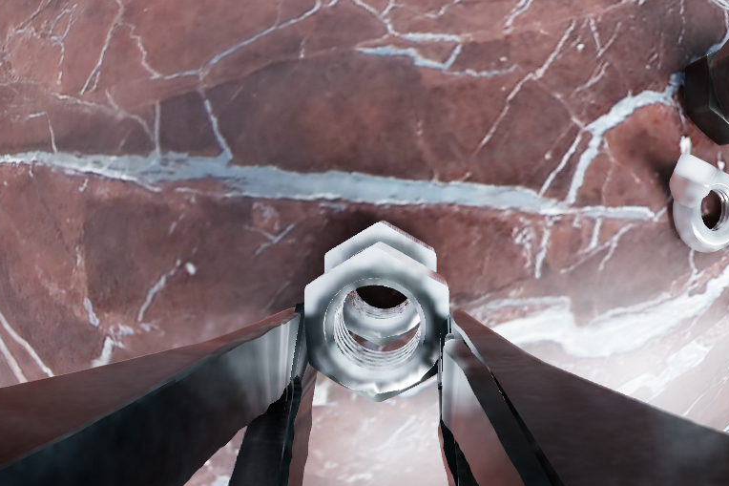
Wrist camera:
> I want to know the distance between the gripper fingertips and the black metal hardware at pixel (697, 87). Report lengths in centimeters. Roughly is fine.
10 centimeters
> What side-to-side motion aligns the claw with the small silver nut at pixel (688, 183), in centimeters? Roughly is fine.
7 centimeters right
> how much up/down does the arm need to go, in the gripper's own frame, to face the small silver nut at pixel (688, 183) straight on
Report lengths in centimeters. Roughly is fine.
3 centimeters up
> Question for the scene: gripper goes 3.9 centimeters ahead in its facing direction — is the small silver nut at pixel (688, 183) still beyond it? Return a boolean.
false
